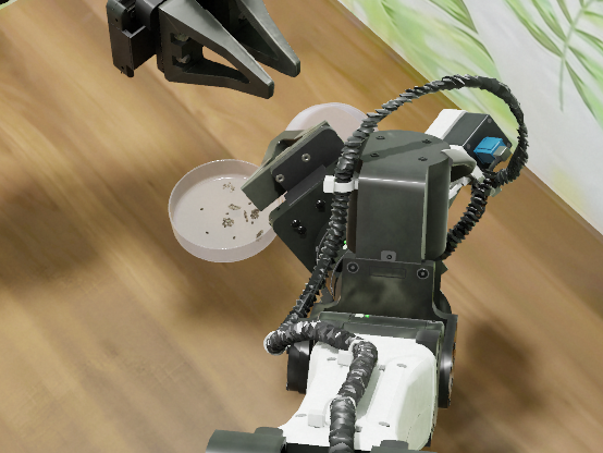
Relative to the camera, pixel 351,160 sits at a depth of 0.865 m.
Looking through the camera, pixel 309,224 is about 0.991 m away.
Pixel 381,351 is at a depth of 0.799 m.
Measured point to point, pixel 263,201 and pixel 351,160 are 0.152 m apart.
